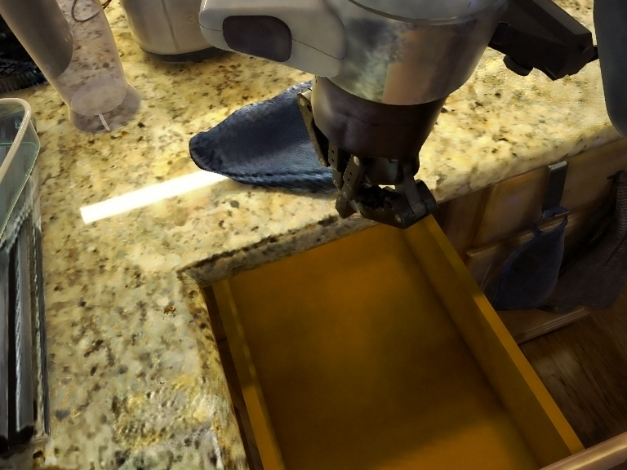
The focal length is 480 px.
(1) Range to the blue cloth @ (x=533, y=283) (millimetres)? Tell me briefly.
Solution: Maybe 734 millimetres.
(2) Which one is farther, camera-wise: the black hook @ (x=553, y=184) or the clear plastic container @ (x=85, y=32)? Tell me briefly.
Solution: The black hook, I'd say.
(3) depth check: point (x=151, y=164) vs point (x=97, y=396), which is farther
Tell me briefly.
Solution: Point (x=151, y=164) is further away.
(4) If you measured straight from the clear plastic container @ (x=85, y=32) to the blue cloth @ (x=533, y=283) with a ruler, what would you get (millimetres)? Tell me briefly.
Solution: Approximately 676 millimetres.
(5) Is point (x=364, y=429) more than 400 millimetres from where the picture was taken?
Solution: Yes
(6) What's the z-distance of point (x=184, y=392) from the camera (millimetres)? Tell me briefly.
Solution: Somewhere near 395 millimetres.
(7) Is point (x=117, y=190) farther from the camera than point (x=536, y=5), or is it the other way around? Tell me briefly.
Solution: It would be point (x=117, y=190).
